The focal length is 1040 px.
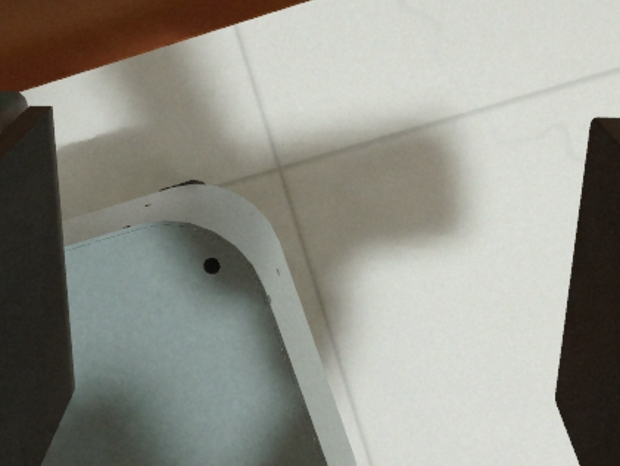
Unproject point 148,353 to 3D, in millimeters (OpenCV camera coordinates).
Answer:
(-121, 89, 765)

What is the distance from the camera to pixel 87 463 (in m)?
0.789

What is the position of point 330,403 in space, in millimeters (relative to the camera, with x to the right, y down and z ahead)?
(18, 146, 888)

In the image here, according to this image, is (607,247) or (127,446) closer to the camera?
(607,247)

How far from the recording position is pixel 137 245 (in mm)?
747

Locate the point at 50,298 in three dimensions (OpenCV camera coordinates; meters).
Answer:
(-0.023, 0.006, 0.090)

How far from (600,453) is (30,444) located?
0.046m

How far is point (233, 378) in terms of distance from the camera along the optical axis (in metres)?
0.767

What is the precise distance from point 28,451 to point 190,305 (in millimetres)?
676

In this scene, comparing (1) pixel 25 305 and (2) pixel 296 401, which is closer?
(1) pixel 25 305

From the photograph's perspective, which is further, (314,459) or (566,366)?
(314,459)

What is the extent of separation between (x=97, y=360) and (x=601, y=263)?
0.714 m

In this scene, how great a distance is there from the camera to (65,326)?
95 millimetres

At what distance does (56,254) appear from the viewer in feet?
0.301

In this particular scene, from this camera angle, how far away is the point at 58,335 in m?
0.093

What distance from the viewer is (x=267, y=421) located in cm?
77.3

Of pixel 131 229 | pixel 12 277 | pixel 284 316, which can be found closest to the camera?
pixel 12 277

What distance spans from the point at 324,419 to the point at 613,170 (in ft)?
2.510

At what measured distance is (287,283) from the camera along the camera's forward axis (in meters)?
0.861

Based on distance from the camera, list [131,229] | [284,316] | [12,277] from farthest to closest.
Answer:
[284,316], [131,229], [12,277]

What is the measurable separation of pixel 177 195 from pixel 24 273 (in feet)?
2.492

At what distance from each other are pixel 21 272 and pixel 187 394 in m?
0.704

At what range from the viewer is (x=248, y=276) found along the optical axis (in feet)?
2.454
